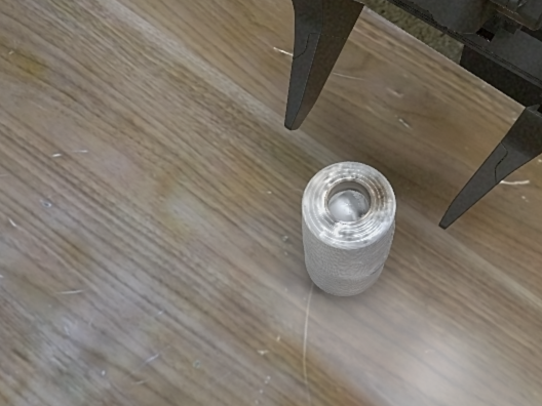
**Question:** Any idea how wide the white string spool is? (Unit: inches) Leave out the unit.
**Answer:** 2.0

**Question:** How far is the white string spool from where the picture was taken? (Unit: inches) Leave out the unit.
**Answer:** 14.1

